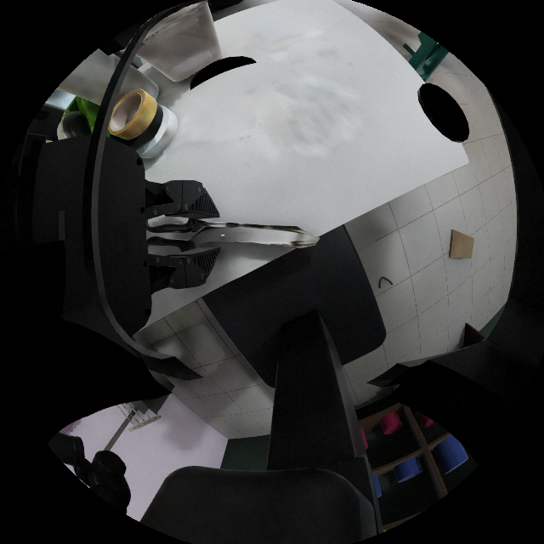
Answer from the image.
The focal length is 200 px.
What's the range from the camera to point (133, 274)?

0.067 m or so.

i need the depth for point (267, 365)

Looks like 0.750 m.

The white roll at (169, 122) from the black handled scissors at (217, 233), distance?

Around 0.170 m, point to point.

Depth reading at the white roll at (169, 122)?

It's roughly 0.175 m from the lens.

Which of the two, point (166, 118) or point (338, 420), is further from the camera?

Probably point (338, 420).

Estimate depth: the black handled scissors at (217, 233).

About 0.201 m from the camera.

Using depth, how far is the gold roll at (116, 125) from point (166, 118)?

About 0.068 m apart.

